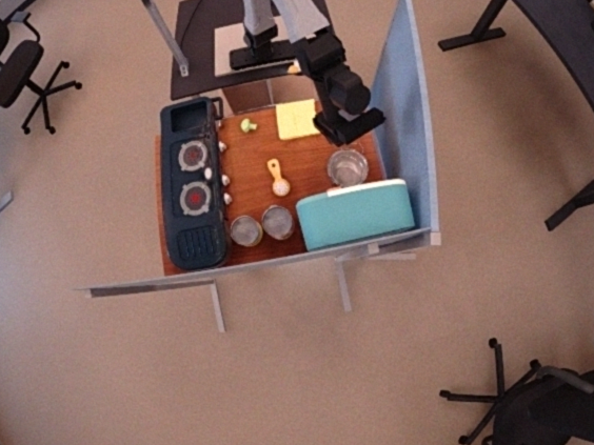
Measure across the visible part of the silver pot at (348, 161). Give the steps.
Actual span: about 9.9 cm
Opposite edges: (329, 176), (365, 158)
Span in pixels = sqrt((365 - 329)^2 + (176 - 158)^2) = 40 px
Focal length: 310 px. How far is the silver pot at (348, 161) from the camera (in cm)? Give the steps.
Distance = focal length * actual span / span in pixels = 310 * 9.9 / 40 = 76.7 cm
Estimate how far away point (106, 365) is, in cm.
122.5
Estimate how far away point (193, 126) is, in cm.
75.2
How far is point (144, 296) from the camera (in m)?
1.329
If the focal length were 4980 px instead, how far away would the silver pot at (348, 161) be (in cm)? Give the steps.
Distance = focal length * actual span / span in pixels = 4980 * 9.9 / 40 = 1232.5 cm
